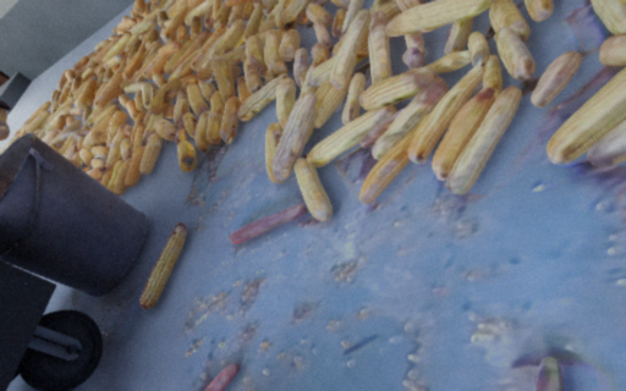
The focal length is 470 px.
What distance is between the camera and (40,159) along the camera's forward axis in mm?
1065

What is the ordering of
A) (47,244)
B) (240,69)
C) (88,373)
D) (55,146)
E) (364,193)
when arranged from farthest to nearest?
1. (55,146)
2. (240,69)
3. (47,244)
4. (88,373)
5. (364,193)

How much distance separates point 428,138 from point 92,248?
33.34 inches

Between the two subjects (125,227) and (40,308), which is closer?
(40,308)

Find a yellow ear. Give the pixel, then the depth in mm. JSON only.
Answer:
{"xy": [225, 65], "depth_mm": 1388}

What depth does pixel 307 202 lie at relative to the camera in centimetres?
88.1

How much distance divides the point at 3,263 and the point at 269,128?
1.964ft

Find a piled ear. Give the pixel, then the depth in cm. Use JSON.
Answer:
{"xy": [281, 163], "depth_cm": 97.3}

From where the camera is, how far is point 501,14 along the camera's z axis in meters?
0.824

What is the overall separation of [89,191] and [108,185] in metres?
0.429

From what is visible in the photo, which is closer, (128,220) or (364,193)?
(364,193)

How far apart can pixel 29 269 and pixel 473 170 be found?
3.403 ft

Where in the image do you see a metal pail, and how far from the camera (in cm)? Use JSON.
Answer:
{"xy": [45, 241], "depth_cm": 107.6}

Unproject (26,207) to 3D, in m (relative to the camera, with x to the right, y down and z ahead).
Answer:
(-0.630, 0.025, 1.029)

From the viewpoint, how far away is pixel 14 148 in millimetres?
1218

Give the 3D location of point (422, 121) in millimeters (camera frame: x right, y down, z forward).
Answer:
(192, -130, 823)

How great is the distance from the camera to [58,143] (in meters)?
2.068

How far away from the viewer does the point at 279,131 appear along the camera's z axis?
108.7 cm

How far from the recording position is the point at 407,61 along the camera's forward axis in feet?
3.081

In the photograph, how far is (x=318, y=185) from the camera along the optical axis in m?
0.894
